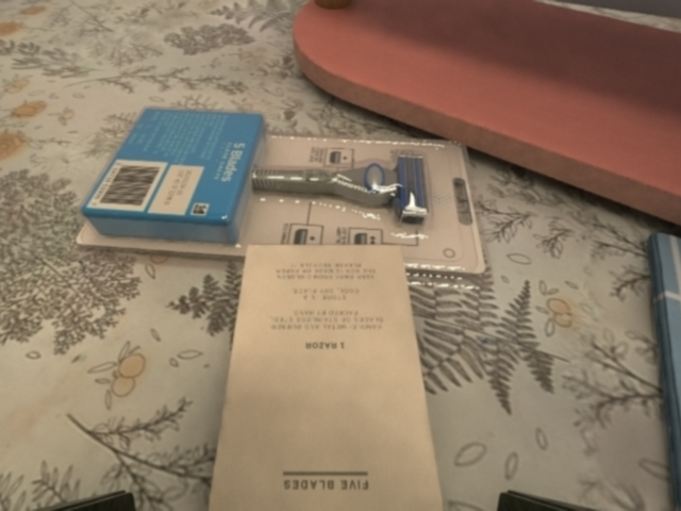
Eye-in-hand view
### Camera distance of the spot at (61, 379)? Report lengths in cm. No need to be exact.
About 13 cm

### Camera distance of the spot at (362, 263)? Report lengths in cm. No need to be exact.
About 13 cm

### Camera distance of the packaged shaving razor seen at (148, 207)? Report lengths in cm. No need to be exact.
About 15 cm

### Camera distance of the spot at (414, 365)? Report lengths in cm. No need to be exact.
About 11 cm

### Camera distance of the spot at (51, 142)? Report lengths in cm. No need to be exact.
About 21 cm

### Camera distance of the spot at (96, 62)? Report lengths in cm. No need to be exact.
About 27 cm

